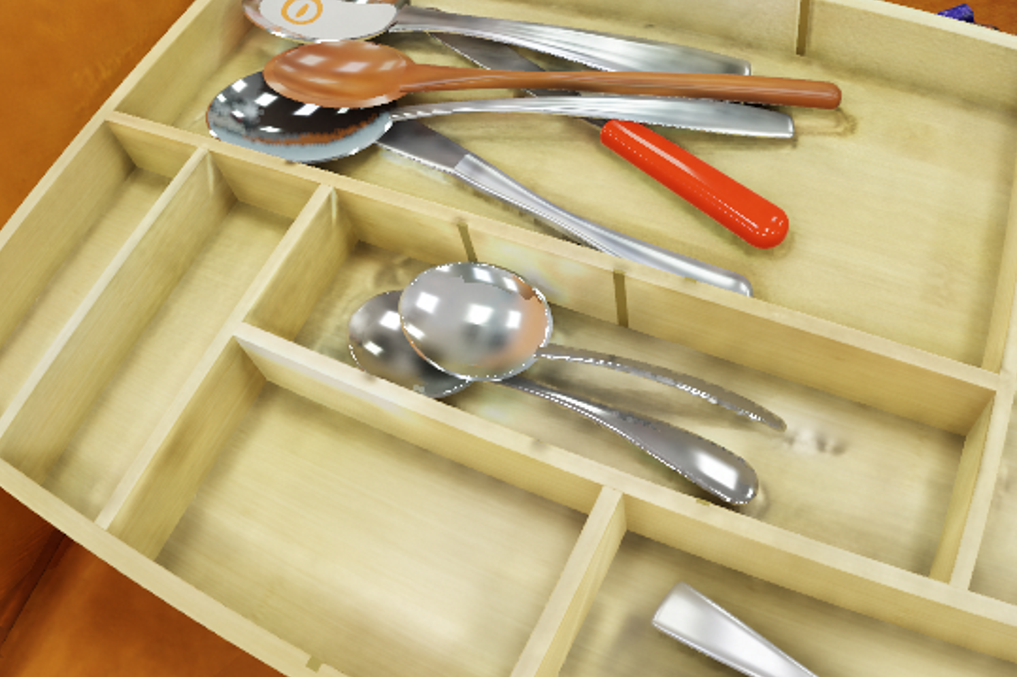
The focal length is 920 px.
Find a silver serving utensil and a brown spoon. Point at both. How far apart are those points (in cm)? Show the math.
Silver serving utensil: pixel (300, 123), depth ≈ 38.2 cm
Brown spoon: pixel (363, 66), depth ≈ 37.7 cm
Difference across the image ≈ 3.5 cm
Depth difference = 38.2 - 37.7 = 0.5 cm
Distance = √(difference across the image² + depth difference²) = √(3.5² + 0.5²) = 3.5 cm
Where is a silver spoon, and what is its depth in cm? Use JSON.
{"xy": [438, 319], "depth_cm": 30.9}
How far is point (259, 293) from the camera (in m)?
0.298
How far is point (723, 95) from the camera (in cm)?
33.6
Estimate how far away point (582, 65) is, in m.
0.375
